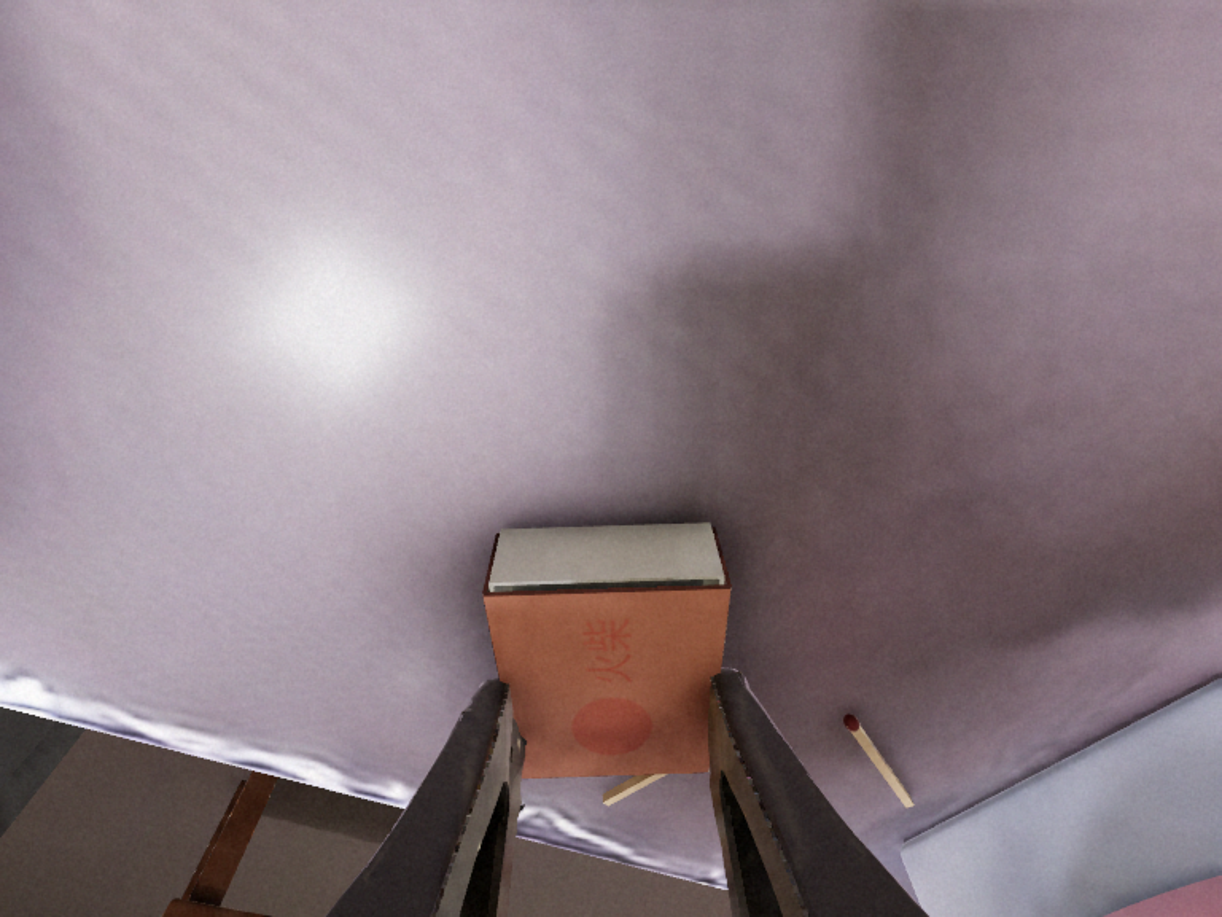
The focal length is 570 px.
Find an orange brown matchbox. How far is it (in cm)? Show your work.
Position in the image: (567, 602)
Edge pixels: (495, 654), (723, 647)
Span in the image = √((723 - 495)² + (654 - 647)²) = 228 px
True span ≈ 3.5 cm
Distance = focal length · true span / span in the image = 570 · 3.5 / 228 = 8.8 cm
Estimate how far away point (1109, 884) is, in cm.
11.6
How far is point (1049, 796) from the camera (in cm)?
13.1
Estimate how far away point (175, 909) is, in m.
0.551
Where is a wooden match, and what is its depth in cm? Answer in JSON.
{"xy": [880, 763], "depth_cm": 12.8}
